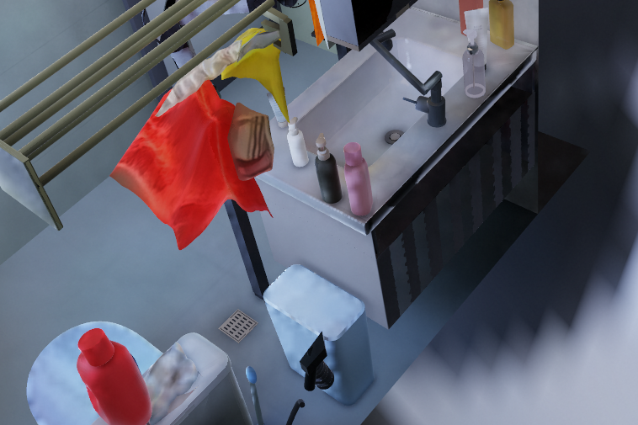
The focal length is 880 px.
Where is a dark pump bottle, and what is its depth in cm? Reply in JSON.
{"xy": [329, 163], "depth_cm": 215.3}
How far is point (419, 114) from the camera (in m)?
2.608
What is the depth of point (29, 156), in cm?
145.7
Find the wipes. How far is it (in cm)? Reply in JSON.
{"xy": [179, 369], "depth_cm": 200.3}
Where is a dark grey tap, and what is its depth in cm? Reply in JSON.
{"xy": [435, 105], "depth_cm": 231.7}
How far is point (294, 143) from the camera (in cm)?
230.7
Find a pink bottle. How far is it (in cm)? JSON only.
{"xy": [364, 199], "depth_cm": 214.2}
